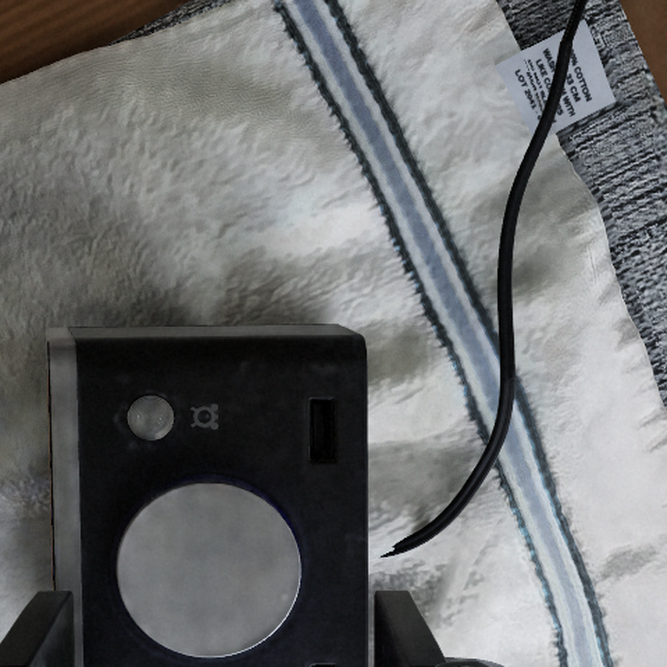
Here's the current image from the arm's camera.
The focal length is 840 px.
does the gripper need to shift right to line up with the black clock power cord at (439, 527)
yes

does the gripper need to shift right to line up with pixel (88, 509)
no

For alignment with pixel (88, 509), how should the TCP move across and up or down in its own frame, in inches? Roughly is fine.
1 inch left, then 1 inch up

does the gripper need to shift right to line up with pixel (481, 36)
yes

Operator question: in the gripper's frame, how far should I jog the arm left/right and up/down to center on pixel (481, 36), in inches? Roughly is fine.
3 inches right, then 6 inches up

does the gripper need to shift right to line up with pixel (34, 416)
no

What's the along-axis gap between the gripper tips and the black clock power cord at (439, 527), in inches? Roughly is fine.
2 inches

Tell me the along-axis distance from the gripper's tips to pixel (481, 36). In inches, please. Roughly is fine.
3 inches

